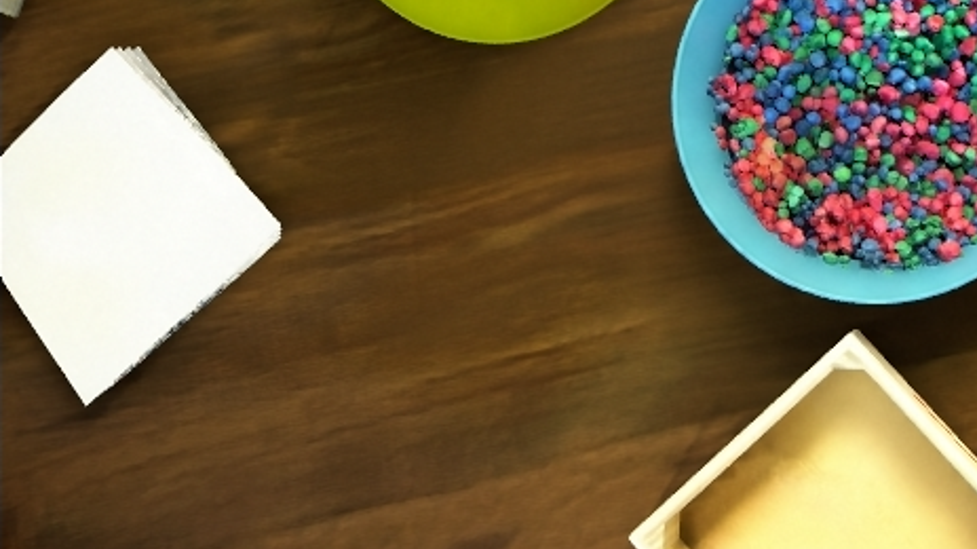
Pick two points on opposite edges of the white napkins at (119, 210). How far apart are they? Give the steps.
Real size ≈ 12.2 cm
Edge pixels: (12, 296), (210, 138)
Size in pixels = sqrt((210 - 12)^2 + (296 - 138)^2) = 253 px
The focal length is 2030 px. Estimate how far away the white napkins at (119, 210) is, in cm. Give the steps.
Depth = focal length * real size / size in pixels = 2030 * 12.2 / 253 = 97.9 cm
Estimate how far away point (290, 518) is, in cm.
96.5
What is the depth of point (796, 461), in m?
0.925
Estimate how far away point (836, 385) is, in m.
0.923
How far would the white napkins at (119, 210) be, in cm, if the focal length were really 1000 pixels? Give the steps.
Depth = focal length * real size / size in pixels = 1000 * 12.2 / 253 = 48.2 cm
